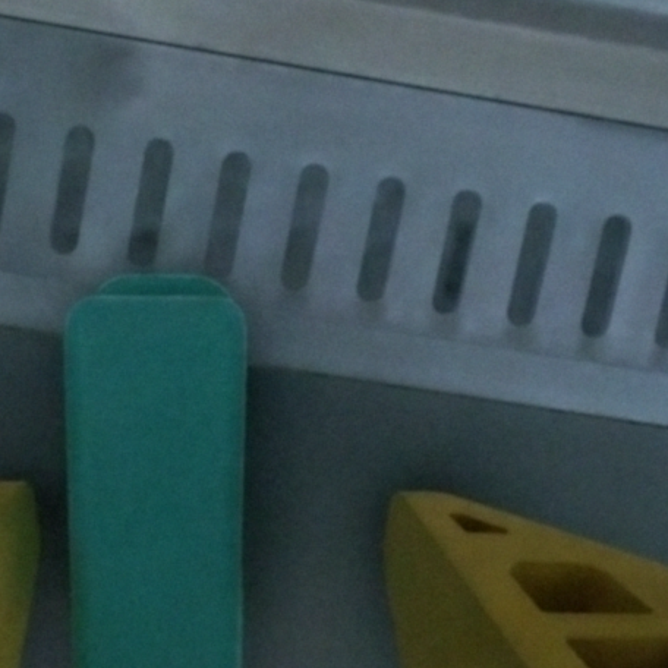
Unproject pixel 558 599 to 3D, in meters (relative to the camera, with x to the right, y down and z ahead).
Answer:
(0.023, 0.028, 0.081)

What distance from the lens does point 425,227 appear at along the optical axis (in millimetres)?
104

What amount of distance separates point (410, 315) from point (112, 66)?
54 millimetres

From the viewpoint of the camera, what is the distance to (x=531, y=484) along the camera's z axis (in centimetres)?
10.9

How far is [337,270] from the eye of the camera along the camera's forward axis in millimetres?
102

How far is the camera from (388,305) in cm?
10.4

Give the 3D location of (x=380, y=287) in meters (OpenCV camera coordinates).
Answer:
(0.008, -0.009, 0.143)

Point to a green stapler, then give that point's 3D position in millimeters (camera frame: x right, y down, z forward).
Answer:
[145, 415], at (-21, 9, 74)

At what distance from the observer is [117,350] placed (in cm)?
7.2

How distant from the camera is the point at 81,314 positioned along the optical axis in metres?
0.072

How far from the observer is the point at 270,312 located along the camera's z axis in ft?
0.326

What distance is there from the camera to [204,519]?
78 mm

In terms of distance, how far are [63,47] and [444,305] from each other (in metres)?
0.086
